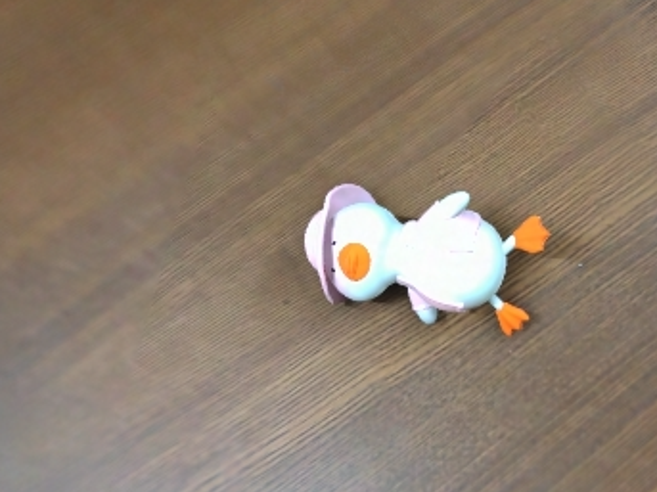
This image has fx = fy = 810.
How far into the scene is the point at 307,473, counting from the camera?
Answer:
About 16.8 in.
Where along the depth axis is the white duck toy located at 454,268, counting from the camera?
Answer:
About 15.8 in.
Distance, the white duck toy located at 454,268 to the point at 596,339?
Answer:
About 3.8 in.
